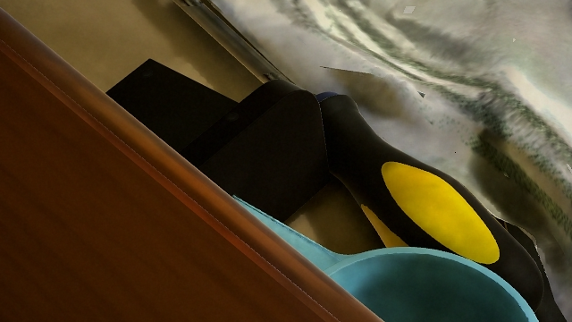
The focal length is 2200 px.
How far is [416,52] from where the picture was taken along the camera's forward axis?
69.3cm

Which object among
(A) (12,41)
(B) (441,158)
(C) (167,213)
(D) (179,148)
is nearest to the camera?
(C) (167,213)

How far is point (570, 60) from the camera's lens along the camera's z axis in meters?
0.682

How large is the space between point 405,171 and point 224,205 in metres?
0.188

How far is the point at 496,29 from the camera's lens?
27.11 inches

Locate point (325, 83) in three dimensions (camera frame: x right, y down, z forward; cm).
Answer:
(1.2, -2.4, 67.9)

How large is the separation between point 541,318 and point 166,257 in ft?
0.681

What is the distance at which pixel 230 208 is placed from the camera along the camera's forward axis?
1.506 ft

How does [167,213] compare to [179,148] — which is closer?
[167,213]

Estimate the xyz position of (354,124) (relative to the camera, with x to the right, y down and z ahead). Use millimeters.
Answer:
(21, -11, 660)

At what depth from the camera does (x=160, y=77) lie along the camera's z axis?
0.641 metres

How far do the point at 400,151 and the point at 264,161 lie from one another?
1.74 inches

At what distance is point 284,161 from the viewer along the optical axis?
0.641 metres

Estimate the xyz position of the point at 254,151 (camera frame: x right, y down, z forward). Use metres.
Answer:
(-0.009, -0.003, 0.627)

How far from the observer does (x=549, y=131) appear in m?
0.641

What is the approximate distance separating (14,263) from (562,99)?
263 millimetres

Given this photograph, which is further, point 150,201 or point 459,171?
point 459,171

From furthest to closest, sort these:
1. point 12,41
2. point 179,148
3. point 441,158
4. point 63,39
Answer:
point 63,39 → point 441,158 → point 179,148 → point 12,41

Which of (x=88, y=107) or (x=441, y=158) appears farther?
(x=441, y=158)

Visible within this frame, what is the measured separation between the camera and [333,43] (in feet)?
2.236

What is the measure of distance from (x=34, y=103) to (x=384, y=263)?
0.535ft

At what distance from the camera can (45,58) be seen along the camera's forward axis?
0.490m

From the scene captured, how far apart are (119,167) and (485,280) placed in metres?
0.171
